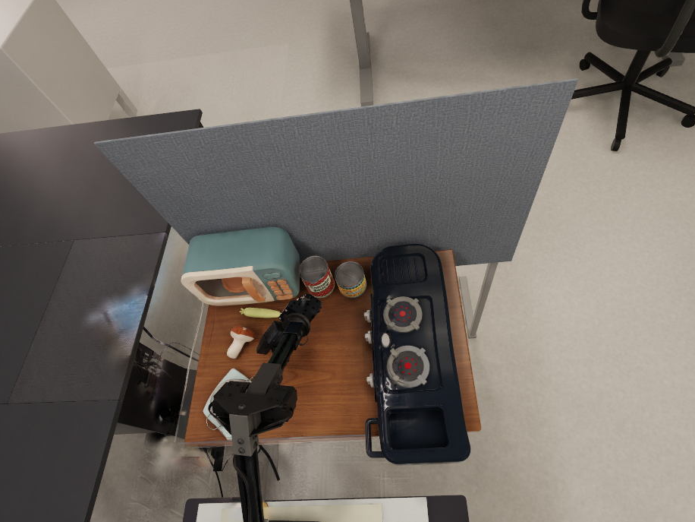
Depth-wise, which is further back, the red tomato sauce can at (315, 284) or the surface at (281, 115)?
Looks like the surface at (281, 115).
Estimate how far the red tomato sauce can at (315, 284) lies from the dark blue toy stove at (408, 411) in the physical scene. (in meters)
I get 0.33 m.
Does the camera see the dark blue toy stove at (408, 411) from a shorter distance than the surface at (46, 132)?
Yep.
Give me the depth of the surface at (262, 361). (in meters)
I'd estimate 0.89 m.
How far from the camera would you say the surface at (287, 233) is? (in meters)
Around 0.90 m.
